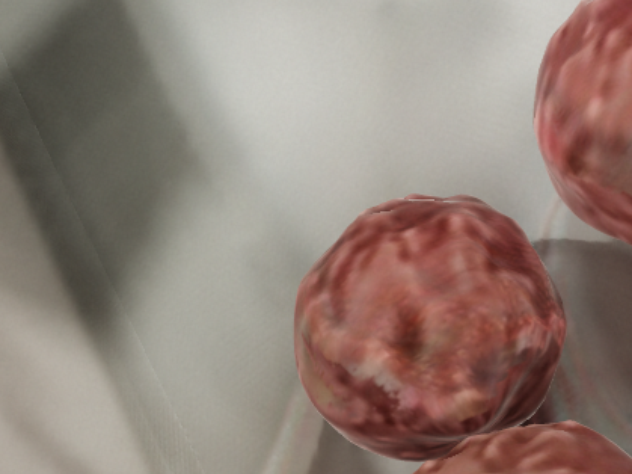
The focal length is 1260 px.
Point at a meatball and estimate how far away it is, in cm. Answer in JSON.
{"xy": [430, 337], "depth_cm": 27.0}
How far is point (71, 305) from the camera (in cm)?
38.6
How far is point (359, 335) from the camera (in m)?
0.275
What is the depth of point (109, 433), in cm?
35.2
